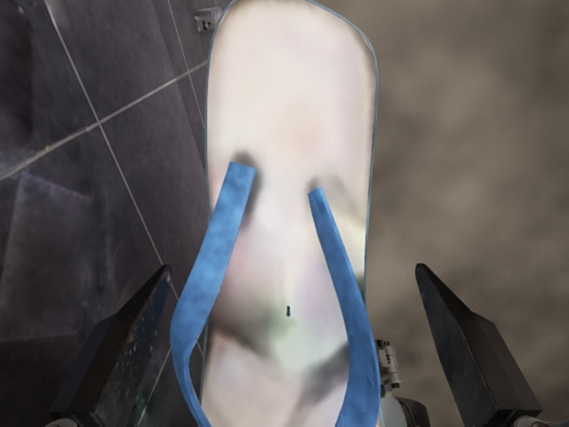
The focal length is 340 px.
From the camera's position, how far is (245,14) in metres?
0.139

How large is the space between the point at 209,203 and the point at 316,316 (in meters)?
0.073

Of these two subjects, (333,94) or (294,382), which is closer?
(333,94)

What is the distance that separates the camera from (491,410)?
8.6 centimetres

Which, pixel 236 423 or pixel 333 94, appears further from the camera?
pixel 236 423

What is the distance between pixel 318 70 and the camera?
0.143 m

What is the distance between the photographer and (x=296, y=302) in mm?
160

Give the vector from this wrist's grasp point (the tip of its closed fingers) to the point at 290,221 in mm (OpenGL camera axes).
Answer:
(-1, 12, -6)

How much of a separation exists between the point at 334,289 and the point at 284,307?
2.5cm

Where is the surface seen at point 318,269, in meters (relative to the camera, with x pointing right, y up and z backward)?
(0.016, -0.026, -0.157)

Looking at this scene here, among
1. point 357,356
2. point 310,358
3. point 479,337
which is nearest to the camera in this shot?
point 479,337

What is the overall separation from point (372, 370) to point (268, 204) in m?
0.081

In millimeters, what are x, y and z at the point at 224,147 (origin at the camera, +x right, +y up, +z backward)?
(-26, 29, -148)

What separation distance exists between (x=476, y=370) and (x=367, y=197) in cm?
7.7

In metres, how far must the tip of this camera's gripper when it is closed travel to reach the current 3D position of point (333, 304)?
0.036

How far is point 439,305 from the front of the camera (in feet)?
0.381

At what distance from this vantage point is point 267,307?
0.160 meters

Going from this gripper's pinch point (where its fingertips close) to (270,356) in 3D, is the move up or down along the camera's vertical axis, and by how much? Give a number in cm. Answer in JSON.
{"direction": "down", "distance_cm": 5.4}

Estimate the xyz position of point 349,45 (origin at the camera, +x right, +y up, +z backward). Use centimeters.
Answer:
(2.7, 6.9, -14.0)

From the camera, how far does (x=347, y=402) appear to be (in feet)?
0.456

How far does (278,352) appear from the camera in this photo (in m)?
0.164

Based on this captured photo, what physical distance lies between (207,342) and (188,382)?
0.026m

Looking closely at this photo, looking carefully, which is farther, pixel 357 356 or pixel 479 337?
pixel 357 356

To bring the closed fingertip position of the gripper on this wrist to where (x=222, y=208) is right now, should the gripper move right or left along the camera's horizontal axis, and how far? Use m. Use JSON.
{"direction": "left", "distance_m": 0.031}

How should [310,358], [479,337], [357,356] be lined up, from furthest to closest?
1. [310,358]
2. [357,356]
3. [479,337]

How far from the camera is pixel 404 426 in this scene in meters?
0.518

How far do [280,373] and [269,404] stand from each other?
0.69 inches
